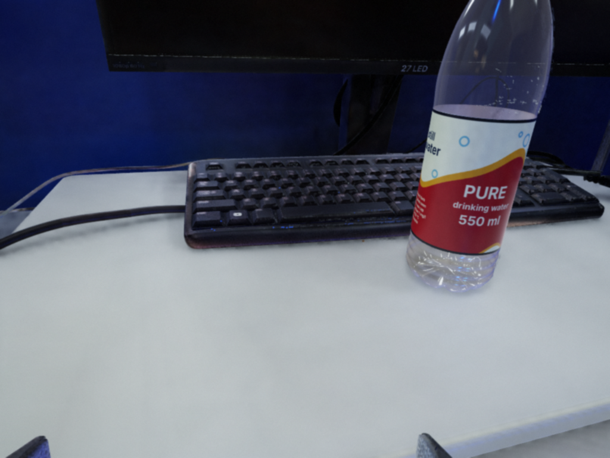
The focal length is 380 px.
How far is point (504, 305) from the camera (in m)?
0.27
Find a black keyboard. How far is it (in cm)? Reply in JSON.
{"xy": [212, 212], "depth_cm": 34.0}
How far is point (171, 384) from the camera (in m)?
0.20
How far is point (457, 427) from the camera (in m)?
0.18
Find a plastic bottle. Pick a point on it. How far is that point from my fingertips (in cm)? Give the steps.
Where the fingertips would meet: at (237, 452), depth ≈ 9.4 cm
Plastic bottle: at (498, 104), depth ≈ 21.7 cm
Forward = object depth − fingertip depth = 21.7 − 9.4 = 12.3 cm
Right of the fingertips ≈ 12.7 cm
Down from the fingertips ≈ -12.6 cm
Total distance = √(forward² + right² + down²) = √(12.3² + 12.7² + (-12.6)²) = 21.7 cm
